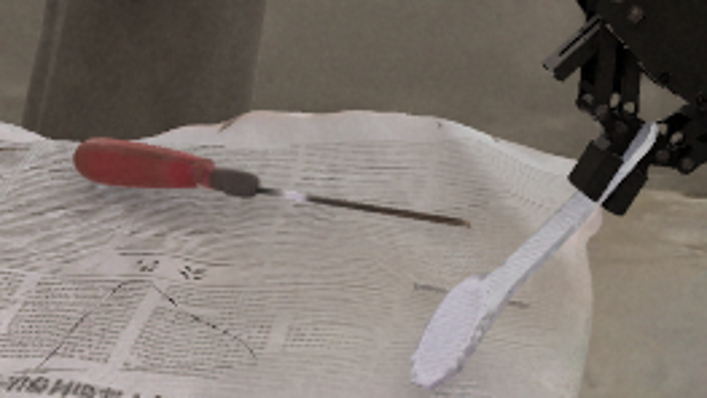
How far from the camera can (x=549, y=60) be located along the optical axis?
1.936 feet

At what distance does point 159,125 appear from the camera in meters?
1.17

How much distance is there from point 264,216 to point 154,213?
2.14 inches

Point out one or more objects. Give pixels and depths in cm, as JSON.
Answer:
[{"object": "red handled screwdriver", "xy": [95, 154], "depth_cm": 80.6}, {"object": "white utensil", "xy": [455, 337], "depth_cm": 64.0}]

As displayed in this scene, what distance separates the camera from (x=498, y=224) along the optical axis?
761mm

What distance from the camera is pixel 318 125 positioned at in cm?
85.3

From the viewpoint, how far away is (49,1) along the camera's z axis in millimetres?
1231

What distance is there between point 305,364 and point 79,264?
5.32 inches

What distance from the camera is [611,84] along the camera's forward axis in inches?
23.02

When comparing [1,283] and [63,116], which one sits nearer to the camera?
[1,283]

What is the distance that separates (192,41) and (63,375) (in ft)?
1.83

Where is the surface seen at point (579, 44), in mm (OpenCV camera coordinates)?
(79, -54, 582)

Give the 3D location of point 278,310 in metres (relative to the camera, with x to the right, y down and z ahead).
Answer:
(-0.032, 0.048, 0.711)

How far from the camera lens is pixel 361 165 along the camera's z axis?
2.695 ft

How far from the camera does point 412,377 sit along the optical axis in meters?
0.65

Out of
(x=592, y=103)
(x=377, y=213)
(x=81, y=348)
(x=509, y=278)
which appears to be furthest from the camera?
(x=377, y=213)

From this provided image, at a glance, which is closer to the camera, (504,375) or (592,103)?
(592,103)

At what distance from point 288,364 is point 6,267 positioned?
15.4cm
